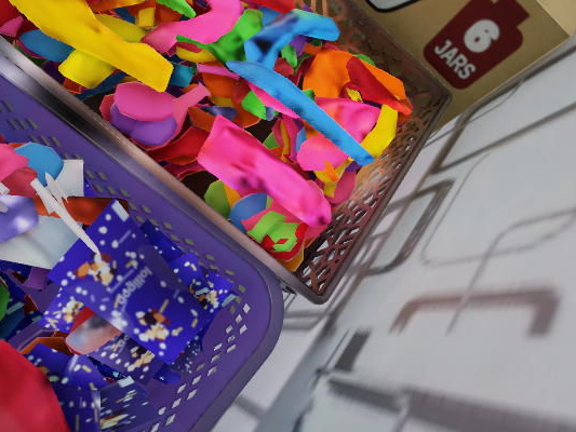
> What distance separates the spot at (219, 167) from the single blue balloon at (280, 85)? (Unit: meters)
Roughly 0.068 metres.
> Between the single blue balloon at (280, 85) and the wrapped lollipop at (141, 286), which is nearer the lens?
The wrapped lollipop.
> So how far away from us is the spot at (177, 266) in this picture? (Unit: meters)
Roughly 0.181 metres.
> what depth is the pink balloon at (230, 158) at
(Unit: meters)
Roughly 0.220 metres.
